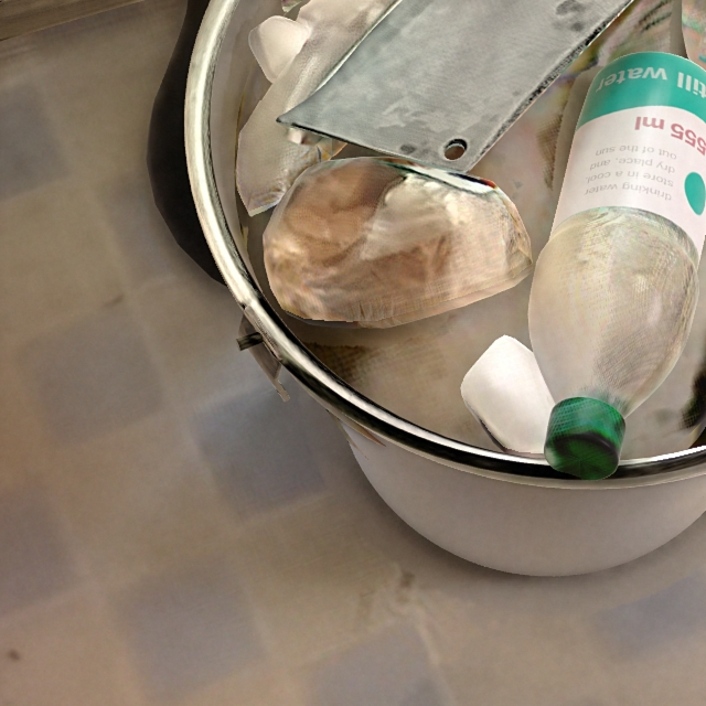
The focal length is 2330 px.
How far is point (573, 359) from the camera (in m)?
0.911
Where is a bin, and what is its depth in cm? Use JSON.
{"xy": [541, 522], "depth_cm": 104.7}
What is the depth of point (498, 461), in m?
0.916
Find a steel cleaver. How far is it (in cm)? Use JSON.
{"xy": [464, 52], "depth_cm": 98.7}
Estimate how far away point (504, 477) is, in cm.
92.6
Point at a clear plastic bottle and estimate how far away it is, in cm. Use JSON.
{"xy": [640, 273], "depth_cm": 91.4}
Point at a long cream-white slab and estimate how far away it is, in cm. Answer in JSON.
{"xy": [279, 151], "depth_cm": 99.8}
